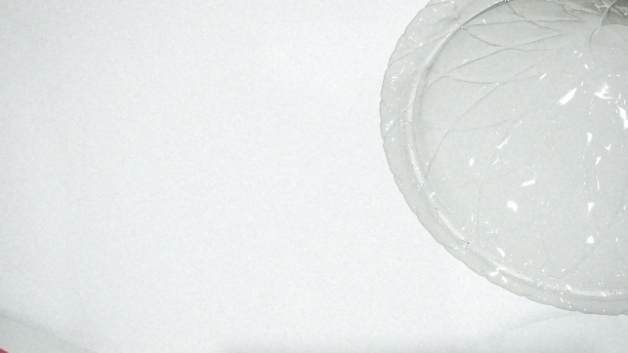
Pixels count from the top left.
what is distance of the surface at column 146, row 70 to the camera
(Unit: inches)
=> 11.3 in
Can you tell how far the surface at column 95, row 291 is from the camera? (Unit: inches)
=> 10.0 in
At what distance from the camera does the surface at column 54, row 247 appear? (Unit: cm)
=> 26.0 cm
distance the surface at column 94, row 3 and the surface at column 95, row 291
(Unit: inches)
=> 4.1 in
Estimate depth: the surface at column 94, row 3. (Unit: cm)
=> 30.1 cm
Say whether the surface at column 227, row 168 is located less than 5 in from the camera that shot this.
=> no
